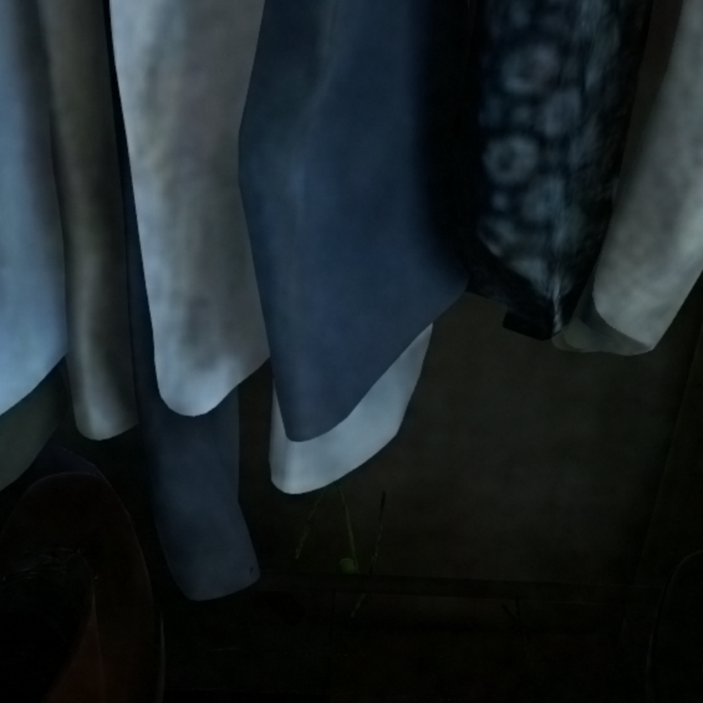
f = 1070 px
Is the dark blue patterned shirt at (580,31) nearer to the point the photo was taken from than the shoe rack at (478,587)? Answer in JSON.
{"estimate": true}
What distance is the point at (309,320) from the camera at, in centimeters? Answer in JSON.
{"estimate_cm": 20.6}
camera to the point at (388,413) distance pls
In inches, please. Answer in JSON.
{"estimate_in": 11.4}
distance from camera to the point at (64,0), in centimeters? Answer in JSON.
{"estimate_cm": 23.0}
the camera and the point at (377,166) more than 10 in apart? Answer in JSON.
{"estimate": false}
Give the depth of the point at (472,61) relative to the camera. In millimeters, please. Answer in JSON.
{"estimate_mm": 208}
